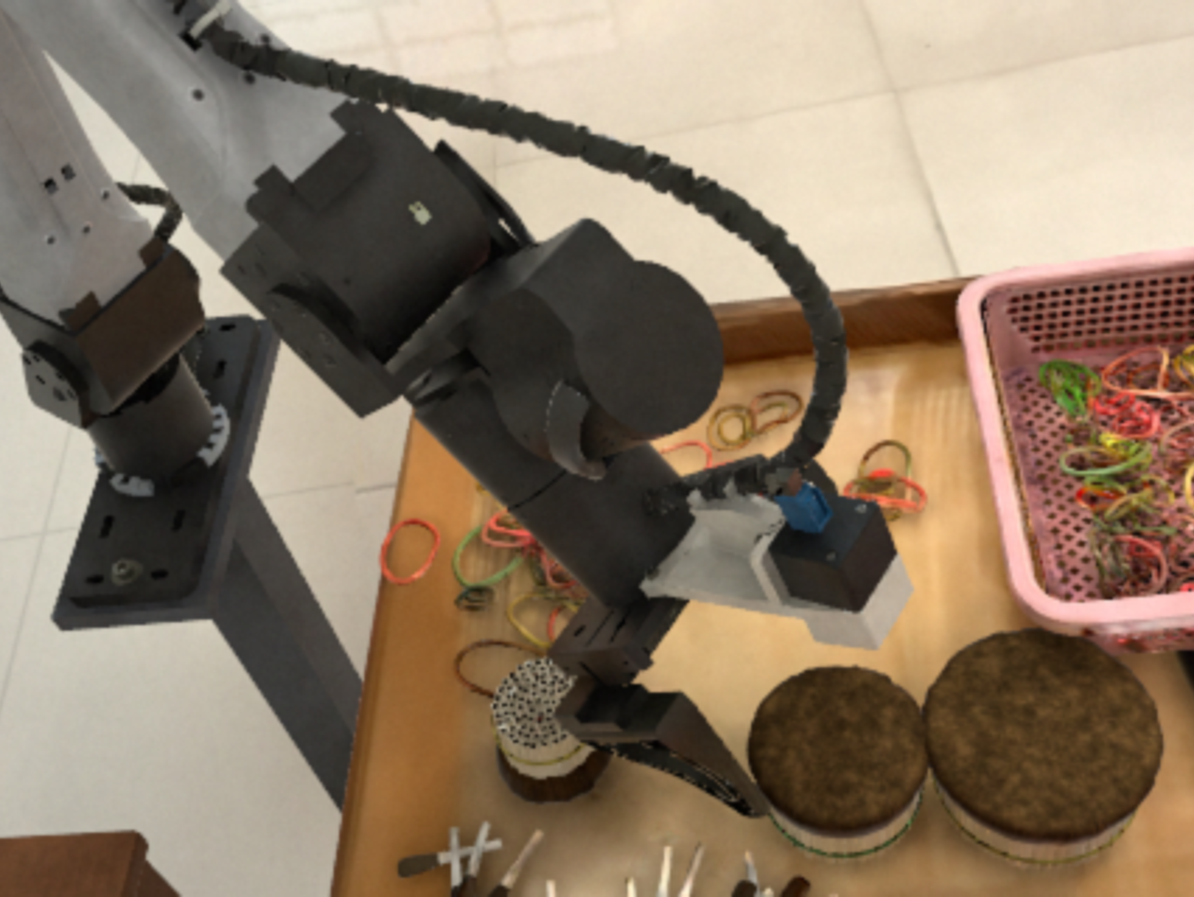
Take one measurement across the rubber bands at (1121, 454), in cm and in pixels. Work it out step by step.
Physical size ≈ 3.8 cm
Opposite edges: (1068, 450), (1151, 457)
Size in the image = sqrt((1151 - 1068)^2 + (457 - 450)^2) = 83 px
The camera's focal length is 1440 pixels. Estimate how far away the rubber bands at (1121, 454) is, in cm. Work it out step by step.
Depth = focal length * physical size / size in the image = 1440 * 3.8 / 83 = 65.9 cm
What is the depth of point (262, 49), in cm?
46.6
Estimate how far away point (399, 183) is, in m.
0.499
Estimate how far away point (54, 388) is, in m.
0.700
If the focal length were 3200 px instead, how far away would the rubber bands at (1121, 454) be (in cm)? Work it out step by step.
Depth = focal length * physical size / size in the image = 3200 * 3.8 / 83 = 146.5 cm
